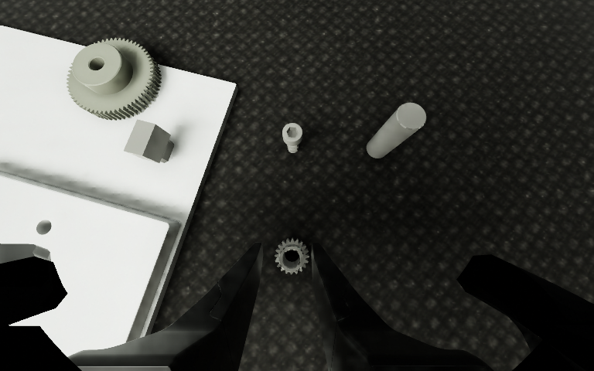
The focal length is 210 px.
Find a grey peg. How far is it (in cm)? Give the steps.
Location: (405, 119)
Endpoints: (385, 121), (404, 139)
Span in the image = √((404 - 385)² + (139 - 121)²) = 26 px
Real span ≈ 1.5 cm
Depth = focal length · real span / span in the image = 210 · 1.5 / 26 = 12.1 cm
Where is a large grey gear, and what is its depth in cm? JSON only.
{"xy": [117, 75], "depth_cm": 14.1}
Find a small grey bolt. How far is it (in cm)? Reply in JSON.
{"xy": [294, 134], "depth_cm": 13.6}
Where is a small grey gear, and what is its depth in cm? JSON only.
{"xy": [298, 265], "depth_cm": 12.4}
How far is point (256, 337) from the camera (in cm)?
13.6
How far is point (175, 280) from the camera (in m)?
0.14
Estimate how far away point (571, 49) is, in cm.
17.6
